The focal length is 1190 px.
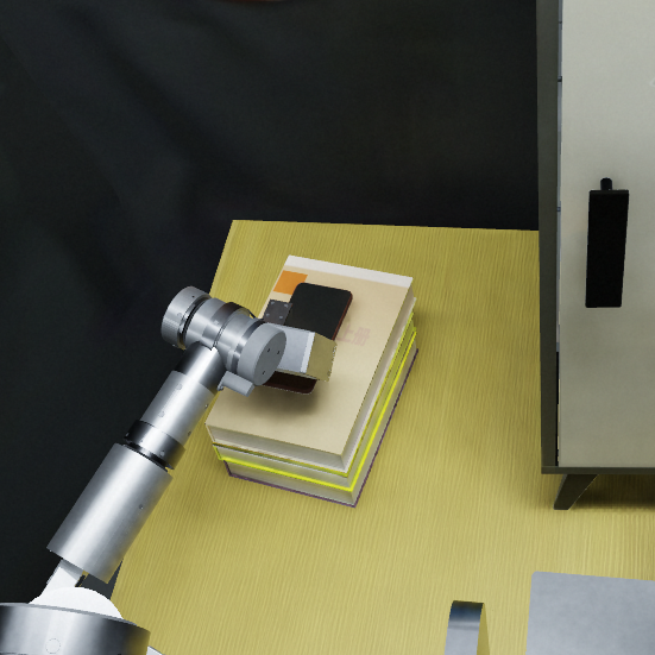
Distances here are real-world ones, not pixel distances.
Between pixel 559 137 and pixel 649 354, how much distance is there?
0.318 m

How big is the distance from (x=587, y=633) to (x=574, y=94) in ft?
1.480

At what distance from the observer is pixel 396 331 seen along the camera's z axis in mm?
1467

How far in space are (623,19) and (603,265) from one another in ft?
0.741

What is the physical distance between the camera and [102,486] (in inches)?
40.60

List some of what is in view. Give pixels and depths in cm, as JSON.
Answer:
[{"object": "bright yellow book", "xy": [288, 467], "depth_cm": 141.9}, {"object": "dark purple book", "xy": [373, 446], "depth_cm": 146.2}]

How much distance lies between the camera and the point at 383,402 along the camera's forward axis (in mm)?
1469

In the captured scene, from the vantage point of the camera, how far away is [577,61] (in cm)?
83.6

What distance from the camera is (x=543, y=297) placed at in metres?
1.054

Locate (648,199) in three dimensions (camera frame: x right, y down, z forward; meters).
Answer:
(0.260, -0.104, 0.939)

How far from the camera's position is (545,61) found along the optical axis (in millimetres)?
842

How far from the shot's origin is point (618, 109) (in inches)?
34.18

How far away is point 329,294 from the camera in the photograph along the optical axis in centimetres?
145.6

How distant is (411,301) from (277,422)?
251 mm

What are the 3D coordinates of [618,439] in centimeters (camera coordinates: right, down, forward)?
(30.2, 11.6, 122.0)
